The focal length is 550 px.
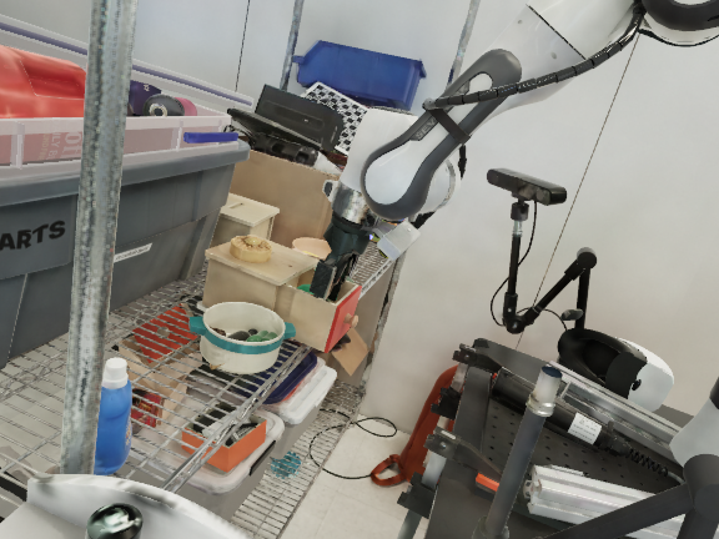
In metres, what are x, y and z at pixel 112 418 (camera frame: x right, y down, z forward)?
(-0.249, 0.151, 0.559)

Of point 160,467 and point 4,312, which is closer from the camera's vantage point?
point 4,312

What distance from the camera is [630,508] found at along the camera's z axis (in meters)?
0.415

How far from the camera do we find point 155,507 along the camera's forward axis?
0.380 m

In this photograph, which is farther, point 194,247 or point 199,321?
point 194,247

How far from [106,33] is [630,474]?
0.788m

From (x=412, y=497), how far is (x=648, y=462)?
1.096 feet

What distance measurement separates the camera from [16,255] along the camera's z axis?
0.620 meters

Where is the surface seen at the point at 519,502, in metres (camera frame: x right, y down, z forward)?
(0.187, 0.271, 0.641)

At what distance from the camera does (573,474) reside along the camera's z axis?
25.47 inches

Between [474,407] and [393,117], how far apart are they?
44.4cm

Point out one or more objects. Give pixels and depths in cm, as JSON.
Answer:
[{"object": "dark rectangular panel", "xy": [278, 122], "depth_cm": 138.5}, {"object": "plastic bin", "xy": [59, 165], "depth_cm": 62.2}, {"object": "small orange container", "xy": [224, 457], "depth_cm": 117.3}]

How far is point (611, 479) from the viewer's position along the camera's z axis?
0.726m

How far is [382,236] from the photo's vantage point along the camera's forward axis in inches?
33.13

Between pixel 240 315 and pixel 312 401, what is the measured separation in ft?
2.191

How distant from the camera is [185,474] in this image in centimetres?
63.3

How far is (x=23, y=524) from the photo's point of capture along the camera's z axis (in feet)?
1.294

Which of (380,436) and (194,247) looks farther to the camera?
(380,436)
